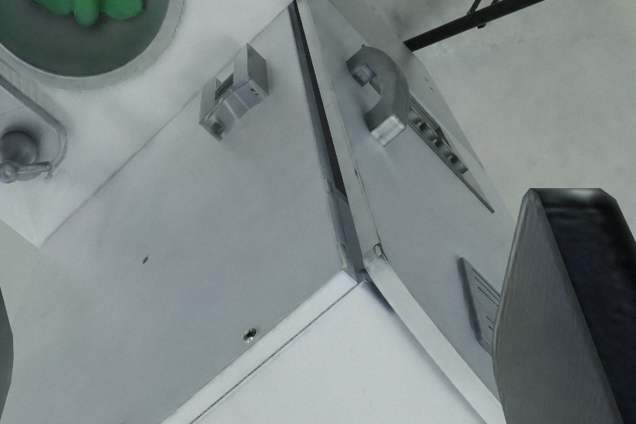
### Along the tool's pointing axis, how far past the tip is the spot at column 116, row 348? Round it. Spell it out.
twenty-six centimetres

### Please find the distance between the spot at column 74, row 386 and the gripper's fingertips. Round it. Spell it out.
forty-four centimetres

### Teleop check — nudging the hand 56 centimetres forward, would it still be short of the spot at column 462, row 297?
no

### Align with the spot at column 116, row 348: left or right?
left

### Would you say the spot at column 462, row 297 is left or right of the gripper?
right

